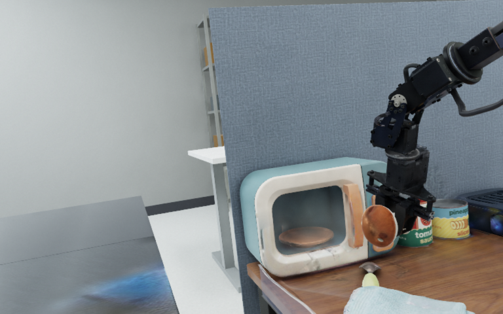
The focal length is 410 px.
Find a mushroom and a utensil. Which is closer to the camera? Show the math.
Mushroom: at (377, 233), depth ≈ 49.6 cm
Utensil: at (372, 267), depth ≈ 58.6 cm
Comparison: 49.6 < 58.6
Answer: mushroom
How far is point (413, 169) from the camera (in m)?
0.501
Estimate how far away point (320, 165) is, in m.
0.663
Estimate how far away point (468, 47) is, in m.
0.399
